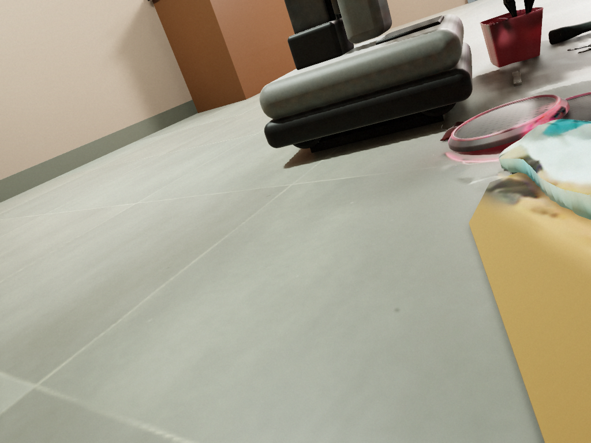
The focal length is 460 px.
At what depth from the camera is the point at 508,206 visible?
591 millimetres

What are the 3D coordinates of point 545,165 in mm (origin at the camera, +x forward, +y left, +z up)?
(602, -323, 72)

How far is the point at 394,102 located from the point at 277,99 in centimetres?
27.3

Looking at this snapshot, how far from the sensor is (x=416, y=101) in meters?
0.993

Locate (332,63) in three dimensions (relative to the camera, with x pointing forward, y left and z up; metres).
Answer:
(1.050, -0.083, 0.357)

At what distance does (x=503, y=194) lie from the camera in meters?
0.626

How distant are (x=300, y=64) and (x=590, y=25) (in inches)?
36.23

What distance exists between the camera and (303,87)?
3.500 ft

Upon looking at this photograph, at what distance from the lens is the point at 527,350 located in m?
0.365

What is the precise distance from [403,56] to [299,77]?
0.242 metres

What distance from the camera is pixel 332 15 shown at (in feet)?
3.807

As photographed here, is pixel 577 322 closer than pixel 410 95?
Yes

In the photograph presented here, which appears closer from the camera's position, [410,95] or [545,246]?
[545,246]

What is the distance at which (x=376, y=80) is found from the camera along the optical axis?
1009 mm

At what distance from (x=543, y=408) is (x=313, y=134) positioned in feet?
2.838

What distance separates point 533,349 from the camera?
1.196 feet

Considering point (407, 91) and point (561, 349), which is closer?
point (561, 349)
